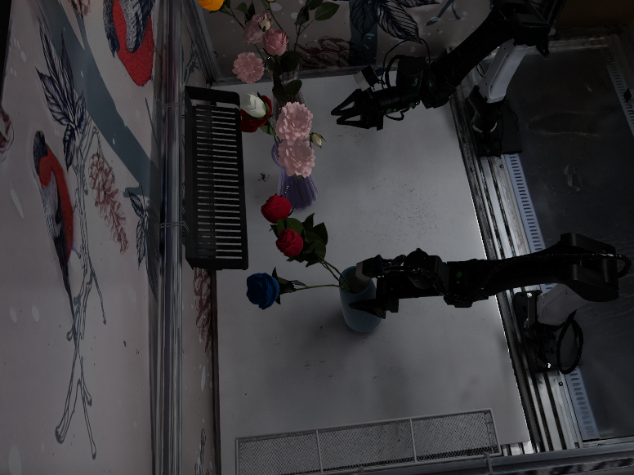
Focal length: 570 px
(1) I'd like the distance from the camera to the black hanging basket at (191, 92).
Solution: 1.2 m
(2) I'd like the distance from the camera to the wire hanging basket at (416, 463).
Solution: 0.9 m
(3) I'd like the distance from the camera to the blue rose at (257, 292).
Solution: 1.0 m
(4) I'd like the distance from the camera to the small pink rose at (278, 42).
Solution: 1.2 m
(5) I'd like the distance from the camera to the surface at (538, 431).
Solution: 1.3 m
(6) I'd like the distance from the camera to the surface at (334, 147).
Solution: 1.6 m
(7) How far from the camera would you say the surface at (273, 352) is?
Solution: 1.4 m
(8) Would you say the surface at (227, 246) sits under 2 m away from the camera?
Solution: Yes
